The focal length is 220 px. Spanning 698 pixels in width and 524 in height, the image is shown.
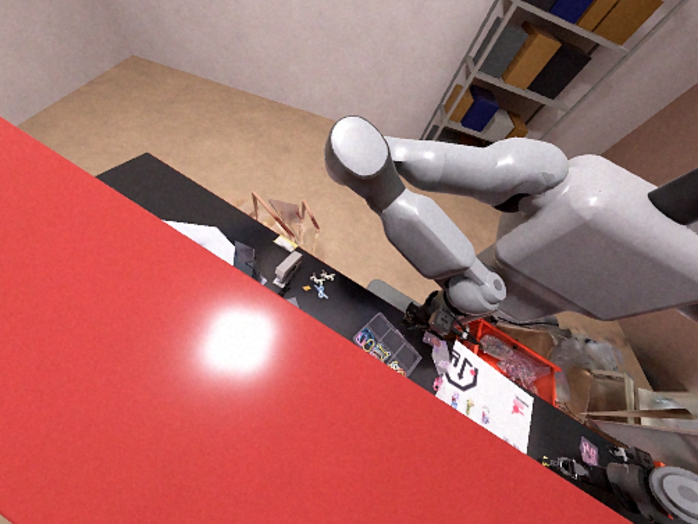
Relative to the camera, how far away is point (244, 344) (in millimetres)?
281

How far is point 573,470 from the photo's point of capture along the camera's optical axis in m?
0.584

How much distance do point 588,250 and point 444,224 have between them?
267mm

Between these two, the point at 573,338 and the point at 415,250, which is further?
the point at 573,338

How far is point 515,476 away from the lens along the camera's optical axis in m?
0.284

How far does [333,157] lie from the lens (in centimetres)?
35.2

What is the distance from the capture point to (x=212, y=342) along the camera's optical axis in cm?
27.3

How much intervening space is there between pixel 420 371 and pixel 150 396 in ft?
2.410

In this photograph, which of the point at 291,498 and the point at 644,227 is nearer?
the point at 291,498

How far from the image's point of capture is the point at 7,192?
0.297 metres

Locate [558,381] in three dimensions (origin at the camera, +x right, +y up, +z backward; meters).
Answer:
(1.023, -0.581, -1.104)

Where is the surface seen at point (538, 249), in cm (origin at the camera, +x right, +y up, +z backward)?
(37.6, 2.6, -44.6)

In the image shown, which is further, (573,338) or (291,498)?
(573,338)

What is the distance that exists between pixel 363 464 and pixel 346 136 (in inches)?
16.83

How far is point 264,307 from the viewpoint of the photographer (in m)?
0.307

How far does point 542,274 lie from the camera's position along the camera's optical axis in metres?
0.481

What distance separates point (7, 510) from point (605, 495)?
4.389ft
